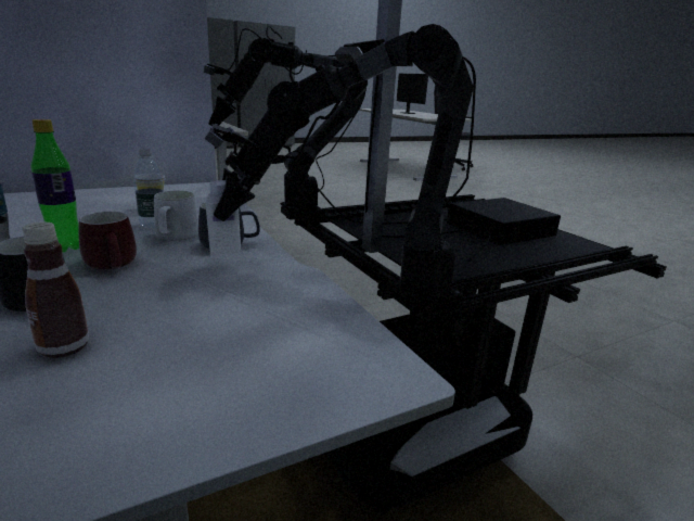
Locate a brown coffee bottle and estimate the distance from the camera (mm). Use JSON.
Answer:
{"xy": [43, 299], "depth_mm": 526}

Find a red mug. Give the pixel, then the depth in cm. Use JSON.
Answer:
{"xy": [104, 238], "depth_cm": 78.2}

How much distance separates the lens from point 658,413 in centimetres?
168.0

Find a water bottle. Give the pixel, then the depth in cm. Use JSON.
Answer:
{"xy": [143, 181], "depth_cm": 99.0}

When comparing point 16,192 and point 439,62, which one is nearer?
point 439,62

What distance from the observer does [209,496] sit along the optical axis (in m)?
1.25

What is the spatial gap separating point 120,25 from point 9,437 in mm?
1221

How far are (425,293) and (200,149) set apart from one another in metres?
1.03

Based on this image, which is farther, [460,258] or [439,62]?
[460,258]

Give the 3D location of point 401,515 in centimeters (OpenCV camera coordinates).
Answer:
(15.0, 69.6, 122.7)

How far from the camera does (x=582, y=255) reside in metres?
1.14

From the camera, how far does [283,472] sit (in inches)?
52.67

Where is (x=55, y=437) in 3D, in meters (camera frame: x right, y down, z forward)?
(-0.286, 0.174, 0.441)

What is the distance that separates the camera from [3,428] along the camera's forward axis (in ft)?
1.47

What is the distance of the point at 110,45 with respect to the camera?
4.175 feet

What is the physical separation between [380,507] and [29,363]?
93.2 cm

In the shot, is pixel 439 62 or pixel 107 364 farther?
pixel 439 62

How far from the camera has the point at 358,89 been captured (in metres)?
1.21

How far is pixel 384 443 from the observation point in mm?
1227

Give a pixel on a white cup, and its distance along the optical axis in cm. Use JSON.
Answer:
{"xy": [170, 212], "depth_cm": 94.2}

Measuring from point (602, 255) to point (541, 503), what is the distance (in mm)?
726
